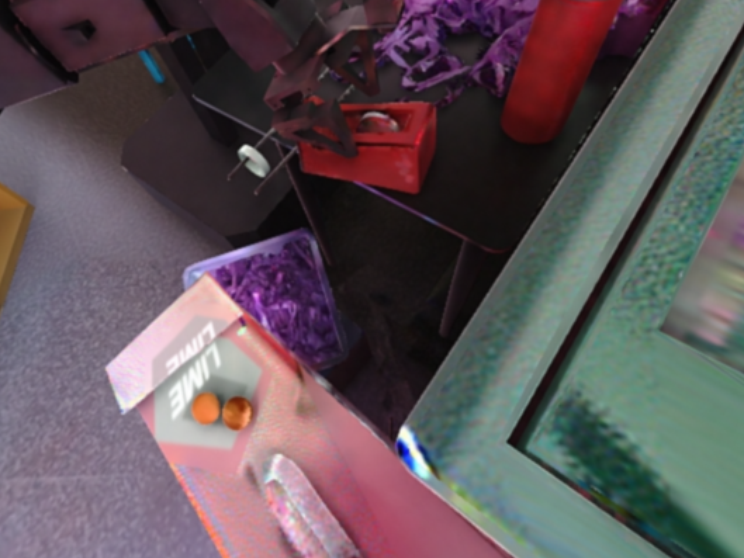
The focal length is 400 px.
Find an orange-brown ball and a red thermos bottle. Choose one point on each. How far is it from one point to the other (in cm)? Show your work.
Orange-brown ball: pixel (234, 416), depth: about 26.3 cm
Red thermos bottle: pixel (546, 76), depth: about 36.7 cm
Offset in the image plane: about 37.7 cm
Depth offset = 36.7 - 26.3 = 10.4 cm
Distance = sqrt(offset in the image plane^2 + depth offset^2) = sqrt(37.7^2 + 10.4^2) = 39.1 cm
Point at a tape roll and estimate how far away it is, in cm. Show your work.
Pixel: (386, 124)
Opposite edges: (358, 122), (396, 122)
Size in pixels = 396 - 358 = 38 px
Actual size: about 3.8 cm
Depth = focal length * actual size / size in pixels = 400 * 3.8 / 38 = 40.0 cm
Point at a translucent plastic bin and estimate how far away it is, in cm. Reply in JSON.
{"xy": [277, 241], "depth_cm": 85.4}
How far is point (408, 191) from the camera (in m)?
0.442
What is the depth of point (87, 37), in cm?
33.4
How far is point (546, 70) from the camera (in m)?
0.362
